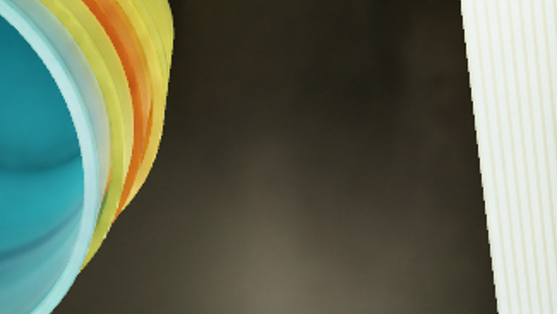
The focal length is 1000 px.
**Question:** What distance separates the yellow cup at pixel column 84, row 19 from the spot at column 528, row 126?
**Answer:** about 0.130 meters

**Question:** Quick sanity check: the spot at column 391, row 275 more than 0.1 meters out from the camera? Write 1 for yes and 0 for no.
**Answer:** 1

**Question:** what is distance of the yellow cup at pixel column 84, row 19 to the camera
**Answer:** about 0.193 meters

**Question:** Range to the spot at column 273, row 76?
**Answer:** about 0.309 meters

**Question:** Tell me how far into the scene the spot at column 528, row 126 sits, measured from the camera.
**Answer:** about 0.268 meters

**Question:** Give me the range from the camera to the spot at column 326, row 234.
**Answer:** about 0.323 meters

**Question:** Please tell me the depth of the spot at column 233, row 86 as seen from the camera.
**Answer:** about 0.311 meters

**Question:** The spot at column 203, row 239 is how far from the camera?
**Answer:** about 0.327 meters

